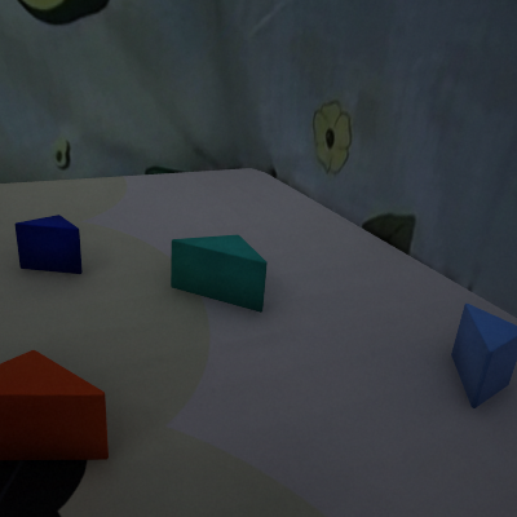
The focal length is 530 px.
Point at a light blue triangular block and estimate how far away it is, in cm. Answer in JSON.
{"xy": [503, 340], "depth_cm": 20.8}
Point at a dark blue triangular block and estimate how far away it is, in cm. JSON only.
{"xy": [36, 246], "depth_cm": 30.1}
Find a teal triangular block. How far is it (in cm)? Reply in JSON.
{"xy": [229, 259], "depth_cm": 27.2}
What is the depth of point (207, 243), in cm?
28.1
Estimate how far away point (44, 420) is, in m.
0.171
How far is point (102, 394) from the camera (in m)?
0.168
